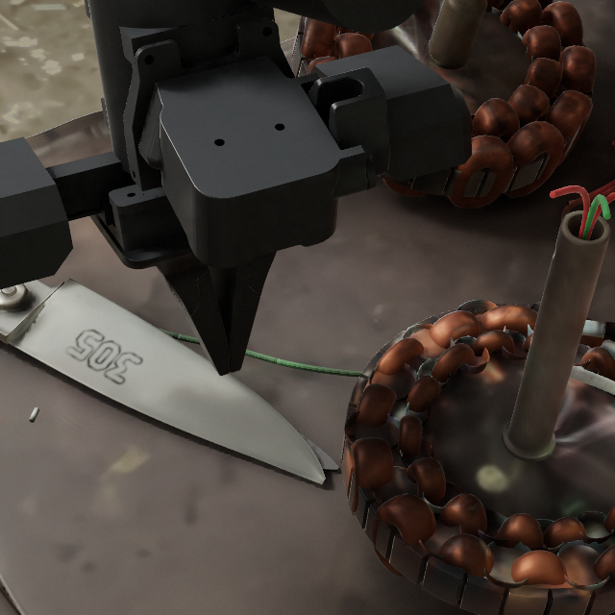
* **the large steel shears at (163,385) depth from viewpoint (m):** 0.707
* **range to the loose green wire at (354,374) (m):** 0.718
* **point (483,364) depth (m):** 0.663
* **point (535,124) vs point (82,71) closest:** point (535,124)
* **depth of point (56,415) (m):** 0.705
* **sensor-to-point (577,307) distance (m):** 0.578
